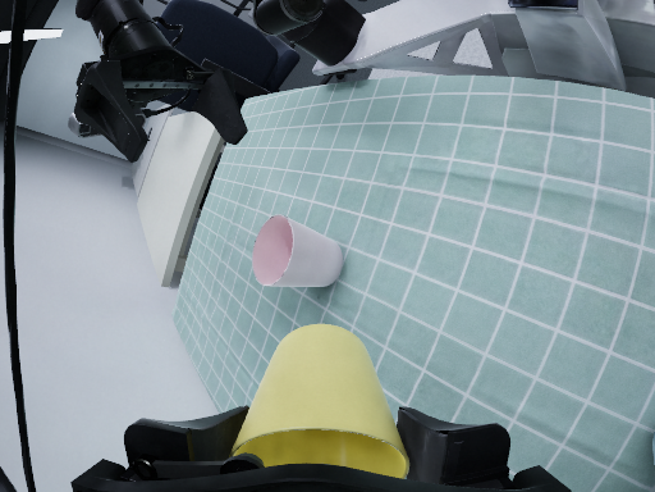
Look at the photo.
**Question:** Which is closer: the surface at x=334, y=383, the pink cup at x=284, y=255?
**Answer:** Looks like the surface at x=334, y=383.

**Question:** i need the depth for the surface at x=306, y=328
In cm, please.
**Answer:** 16.8 centimeters or so.

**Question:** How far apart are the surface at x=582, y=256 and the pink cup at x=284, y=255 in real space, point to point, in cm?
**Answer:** They're about 30.9 centimeters apart.

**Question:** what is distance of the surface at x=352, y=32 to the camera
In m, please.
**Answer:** It's 0.380 meters away.

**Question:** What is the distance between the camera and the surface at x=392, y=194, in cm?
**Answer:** 33.1 centimeters, roughly.

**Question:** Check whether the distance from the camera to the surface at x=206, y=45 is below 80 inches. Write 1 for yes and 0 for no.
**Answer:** 1

